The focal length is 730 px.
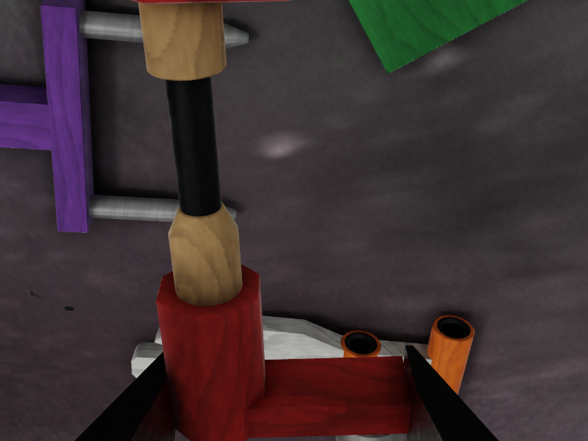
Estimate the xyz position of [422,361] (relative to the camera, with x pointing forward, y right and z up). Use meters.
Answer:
(0.141, 0.025, -0.027)

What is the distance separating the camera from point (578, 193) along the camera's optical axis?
0.228 metres

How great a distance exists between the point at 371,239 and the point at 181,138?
0.432 ft

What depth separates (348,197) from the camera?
229 millimetres

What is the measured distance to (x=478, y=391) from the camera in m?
0.272

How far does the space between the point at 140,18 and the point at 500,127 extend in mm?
138

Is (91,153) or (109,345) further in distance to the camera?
(109,345)

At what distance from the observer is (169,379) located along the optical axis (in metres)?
0.138

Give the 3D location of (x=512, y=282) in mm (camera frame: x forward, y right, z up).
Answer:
(246, 74, -21)

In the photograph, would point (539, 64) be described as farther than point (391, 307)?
No

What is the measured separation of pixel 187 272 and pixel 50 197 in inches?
4.78

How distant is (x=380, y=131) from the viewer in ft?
0.713

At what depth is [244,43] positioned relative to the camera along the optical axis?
0.653ft

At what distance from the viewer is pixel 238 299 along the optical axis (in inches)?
5.06

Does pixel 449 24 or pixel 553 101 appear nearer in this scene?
pixel 449 24

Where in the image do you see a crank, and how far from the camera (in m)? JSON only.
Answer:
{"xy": [216, 389], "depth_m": 0.133}

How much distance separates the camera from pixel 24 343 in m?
0.261

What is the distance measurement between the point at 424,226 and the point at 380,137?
0.035 meters
